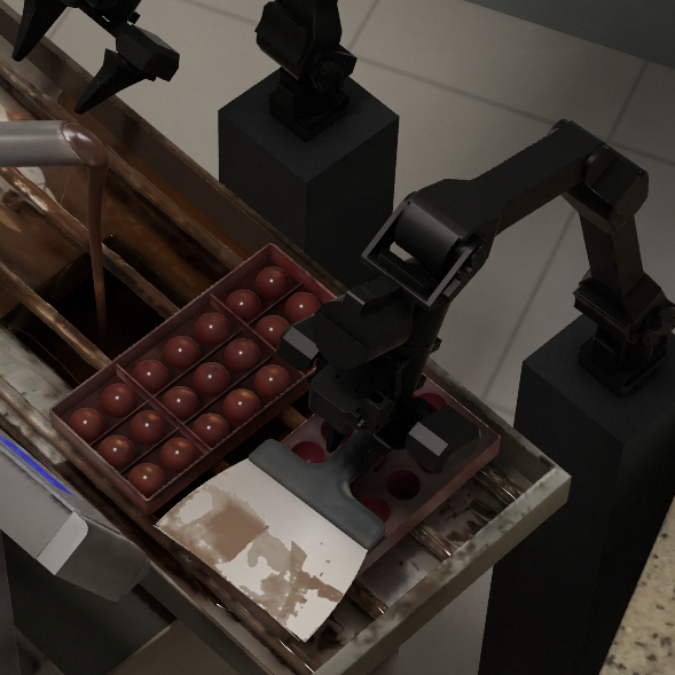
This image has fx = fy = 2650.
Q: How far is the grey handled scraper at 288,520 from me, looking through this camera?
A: 2.28 metres.
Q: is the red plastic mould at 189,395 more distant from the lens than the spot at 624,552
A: Nope.
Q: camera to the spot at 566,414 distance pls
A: 2.69 metres.
